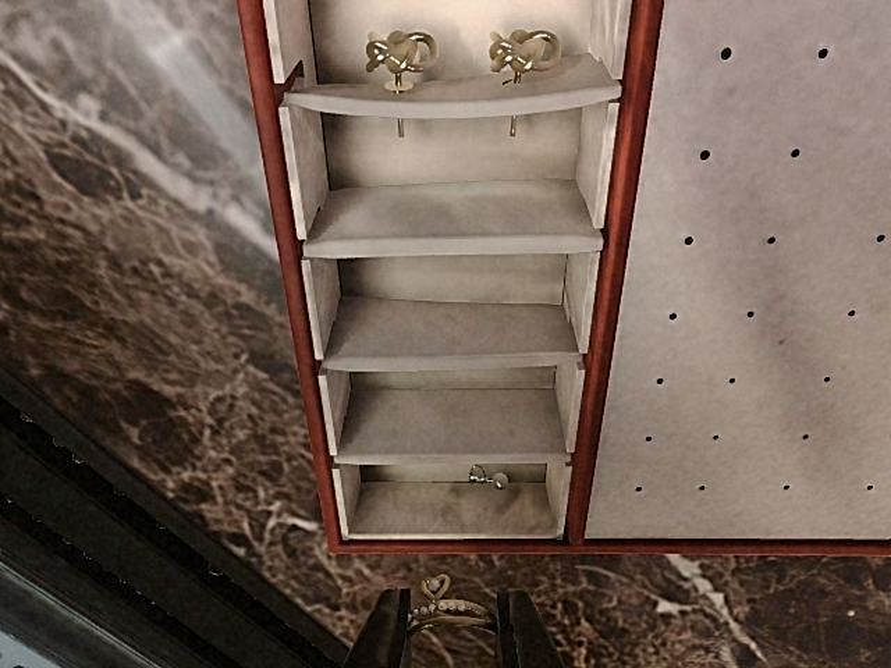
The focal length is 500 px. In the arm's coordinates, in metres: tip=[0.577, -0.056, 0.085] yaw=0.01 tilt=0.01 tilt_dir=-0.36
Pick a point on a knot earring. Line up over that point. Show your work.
Knot earring: pixel (405, 57)
Where the gripper would land: (453, 450)
Gap right in the picture ≈ -0.007 m
Gap up in the picture ≈ 0.092 m
Picture right, in the arm's axes = (cos(yaw), sin(yaw)) = (cos(0.01), sin(0.01)) = (1.000, 0.010)
Picture up, in the arm's axes = (-sin(yaw), cos(yaw)) = (-0.010, 1.000)
Move = gap right * picture right + gap up * picture up = -0.007 * (1.000, 0.010) + 0.092 * (-0.010, 1.000) = (-0.008, 0.092) m
Target = tip + move = (0.577, -0.056) + (-0.008, 0.092) = (0.569, 0.036) m
Distance to move = sqrt((-0.008)^2 + 0.092^2) = 0.092 m
Lined up to begin with (within 0.02 m)? 0.092 >= 0.02, so no
